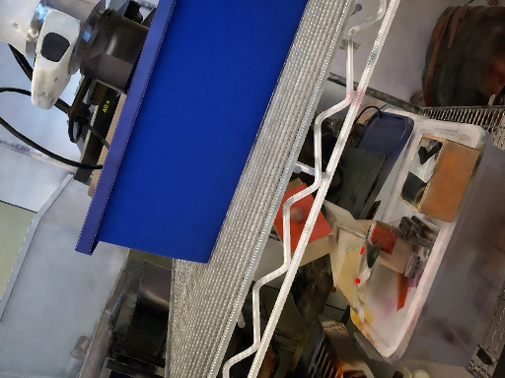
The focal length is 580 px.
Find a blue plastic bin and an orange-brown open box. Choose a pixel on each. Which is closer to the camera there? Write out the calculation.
Blue plastic bin: pixel (219, 43), depth ≈ 56.4 cm
Orange-brown open box: pixel (442, 198), depth ≈ 96.9 cm
Compare the depths: 56.4 < 96.9
Closer to the camera: blue plastic bin
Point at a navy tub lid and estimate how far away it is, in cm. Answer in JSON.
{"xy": [396, 136], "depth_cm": 130.0}
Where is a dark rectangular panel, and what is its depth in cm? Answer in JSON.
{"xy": [363, 162], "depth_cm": 140.1}
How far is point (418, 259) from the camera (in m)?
1.044
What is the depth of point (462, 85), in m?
1.553
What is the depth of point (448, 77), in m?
1.596
